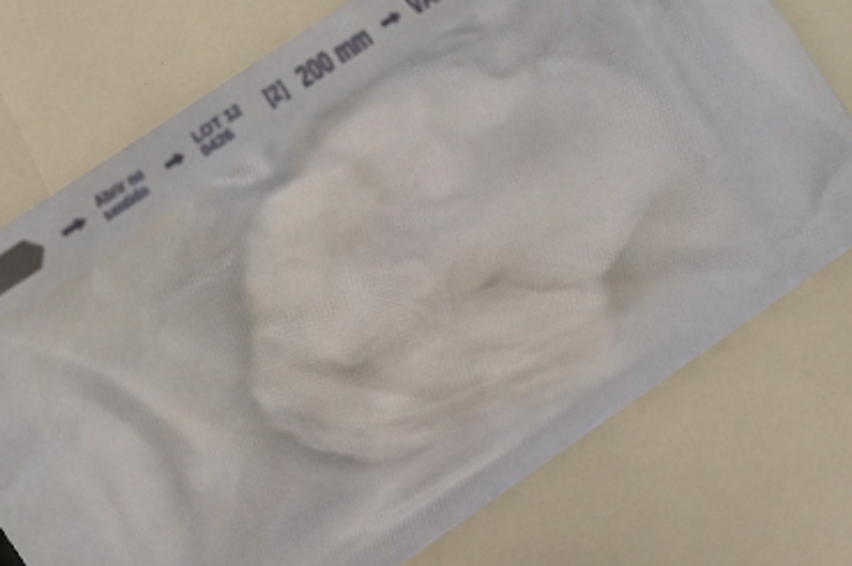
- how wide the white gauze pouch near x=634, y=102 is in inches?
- Maybe 3.8 inches.
